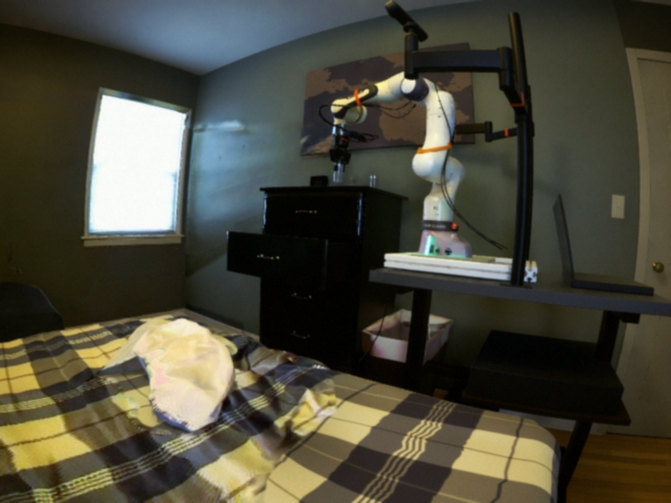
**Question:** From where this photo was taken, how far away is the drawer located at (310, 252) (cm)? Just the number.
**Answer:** 138.7

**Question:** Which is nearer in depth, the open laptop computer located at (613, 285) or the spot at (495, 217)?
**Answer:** open laptop computer located at (613, 285)

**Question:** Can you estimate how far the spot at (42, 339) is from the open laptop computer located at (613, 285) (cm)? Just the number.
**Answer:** 173.4

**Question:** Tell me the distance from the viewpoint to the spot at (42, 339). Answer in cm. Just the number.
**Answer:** 81.4

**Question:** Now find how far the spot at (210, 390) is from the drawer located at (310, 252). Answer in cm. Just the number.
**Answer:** 80.3

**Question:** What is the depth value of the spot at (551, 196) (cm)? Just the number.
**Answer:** 150.2

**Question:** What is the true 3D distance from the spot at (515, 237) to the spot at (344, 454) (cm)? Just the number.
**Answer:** 65.7

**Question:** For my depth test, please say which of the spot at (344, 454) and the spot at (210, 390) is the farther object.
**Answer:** spot at (210, 390)

